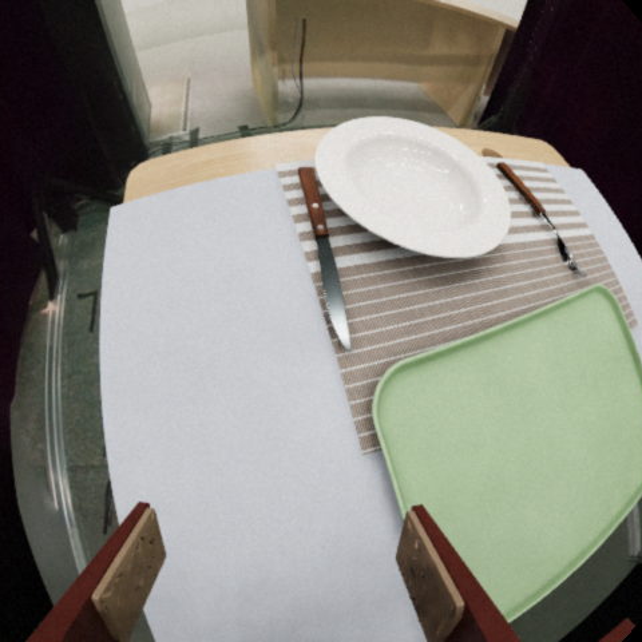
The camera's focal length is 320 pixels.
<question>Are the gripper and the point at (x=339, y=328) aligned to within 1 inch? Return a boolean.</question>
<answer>False</answer>
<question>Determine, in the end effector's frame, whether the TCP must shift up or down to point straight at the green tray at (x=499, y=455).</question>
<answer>down</answer>
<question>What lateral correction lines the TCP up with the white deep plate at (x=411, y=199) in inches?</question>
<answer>5.2 right</answer>
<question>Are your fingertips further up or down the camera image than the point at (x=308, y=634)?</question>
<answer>Up</answer>
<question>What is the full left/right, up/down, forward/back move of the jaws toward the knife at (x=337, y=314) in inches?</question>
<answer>1.6 right, 2.3 up and 6.9 forward</answer>
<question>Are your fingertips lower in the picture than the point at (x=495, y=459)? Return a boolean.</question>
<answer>True</answer>
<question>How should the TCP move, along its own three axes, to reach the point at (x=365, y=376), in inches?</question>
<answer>2.4 right, 0.5 up and 6.3 forward</answer>
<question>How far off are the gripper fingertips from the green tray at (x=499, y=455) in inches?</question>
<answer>8.7</answer>
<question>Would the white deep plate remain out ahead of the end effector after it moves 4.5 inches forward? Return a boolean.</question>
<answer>True</answer>
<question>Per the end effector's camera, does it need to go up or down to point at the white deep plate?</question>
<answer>up</answer>
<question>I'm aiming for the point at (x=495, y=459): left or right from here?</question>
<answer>right</answer>
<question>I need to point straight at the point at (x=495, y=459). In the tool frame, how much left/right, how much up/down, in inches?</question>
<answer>6.8 right and 2.2 down</answer>
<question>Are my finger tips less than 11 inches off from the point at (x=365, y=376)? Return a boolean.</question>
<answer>True</answer>
